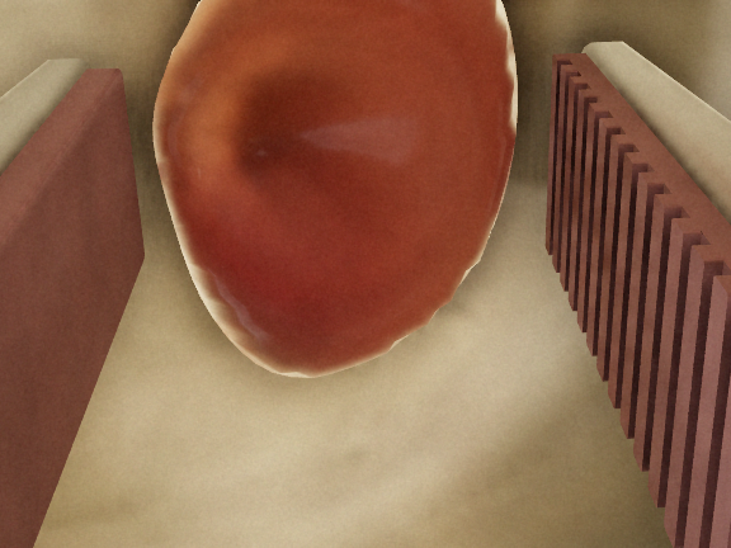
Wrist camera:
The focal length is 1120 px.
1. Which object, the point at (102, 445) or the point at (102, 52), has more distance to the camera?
the point at (102, 445)
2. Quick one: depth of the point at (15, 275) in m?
around 0.069 m
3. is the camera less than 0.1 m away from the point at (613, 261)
yes
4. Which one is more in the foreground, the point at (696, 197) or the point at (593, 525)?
the point at (696, 197)
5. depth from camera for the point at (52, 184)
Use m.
around 0.078 m
